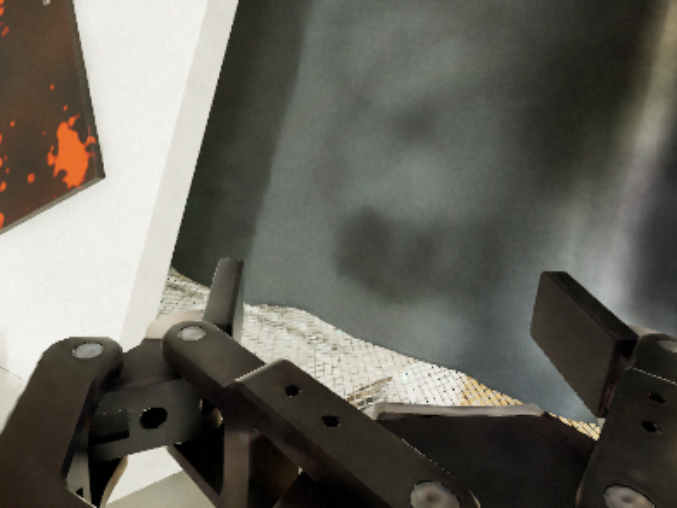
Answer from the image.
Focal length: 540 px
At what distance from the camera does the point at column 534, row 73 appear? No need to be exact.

It's about 10 inches away.

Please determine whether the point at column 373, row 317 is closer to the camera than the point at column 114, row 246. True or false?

False

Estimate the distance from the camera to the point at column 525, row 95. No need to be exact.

Approximately 11 inches.

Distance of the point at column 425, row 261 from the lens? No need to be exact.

The camera is 11 inches from the point at column 425, row 261.

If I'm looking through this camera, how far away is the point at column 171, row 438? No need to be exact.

It's about 4 inches away.

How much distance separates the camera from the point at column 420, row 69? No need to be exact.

I'd say 11 inches.

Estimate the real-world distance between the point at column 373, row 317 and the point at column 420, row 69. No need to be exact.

~5 inches

